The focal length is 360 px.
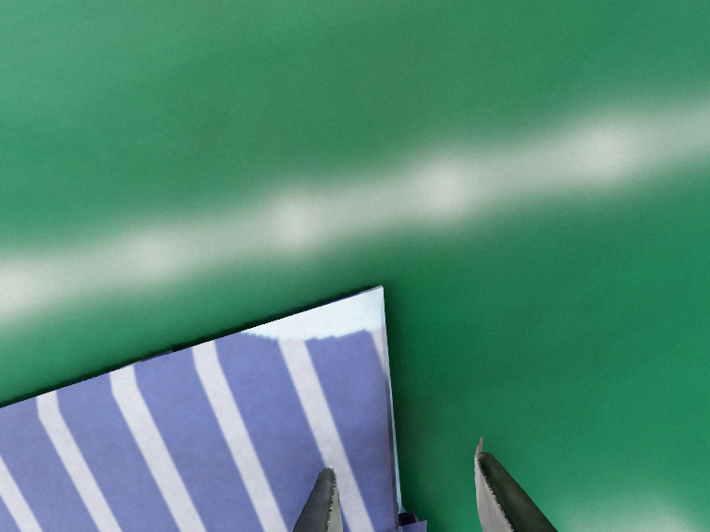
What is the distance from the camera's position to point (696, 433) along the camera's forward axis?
0.113m

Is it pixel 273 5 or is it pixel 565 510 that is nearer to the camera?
pixel 273 5

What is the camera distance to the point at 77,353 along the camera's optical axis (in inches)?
4.45

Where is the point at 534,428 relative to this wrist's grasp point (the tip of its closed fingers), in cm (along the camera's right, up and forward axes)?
(4.5, 0.3, 2.1)

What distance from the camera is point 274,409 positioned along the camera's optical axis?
0.340 feet

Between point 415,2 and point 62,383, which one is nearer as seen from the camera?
point 415,2

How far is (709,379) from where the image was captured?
0.354 feet

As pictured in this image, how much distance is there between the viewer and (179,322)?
4.30 inches

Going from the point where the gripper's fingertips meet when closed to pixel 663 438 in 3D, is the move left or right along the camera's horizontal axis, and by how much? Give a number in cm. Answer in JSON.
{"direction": "right", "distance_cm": 8.6}

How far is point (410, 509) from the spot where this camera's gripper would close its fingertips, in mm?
44

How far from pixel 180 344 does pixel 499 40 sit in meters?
0.122

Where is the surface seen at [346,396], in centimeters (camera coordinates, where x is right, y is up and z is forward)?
(-0.2, -3.7, 10.2)

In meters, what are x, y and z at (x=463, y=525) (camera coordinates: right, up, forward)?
(0.038, -0.091, 0.125)

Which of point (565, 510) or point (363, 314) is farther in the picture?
point (565, 510)

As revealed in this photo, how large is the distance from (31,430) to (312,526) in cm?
9.8

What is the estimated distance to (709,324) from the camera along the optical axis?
0.104m

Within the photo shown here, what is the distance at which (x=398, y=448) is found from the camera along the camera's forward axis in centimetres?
11.8

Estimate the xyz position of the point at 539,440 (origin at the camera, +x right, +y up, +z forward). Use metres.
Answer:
(0.060, -0.057, 0.115)

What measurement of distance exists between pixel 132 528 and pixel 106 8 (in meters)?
0.150

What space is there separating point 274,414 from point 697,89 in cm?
14.1

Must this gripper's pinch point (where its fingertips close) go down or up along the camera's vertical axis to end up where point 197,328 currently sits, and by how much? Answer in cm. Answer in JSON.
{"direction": "up", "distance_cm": 3.6}

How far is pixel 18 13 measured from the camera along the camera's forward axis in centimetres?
9.0

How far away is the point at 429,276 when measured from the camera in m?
0.103

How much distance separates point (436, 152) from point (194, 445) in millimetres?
110

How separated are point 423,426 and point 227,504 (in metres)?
0.065
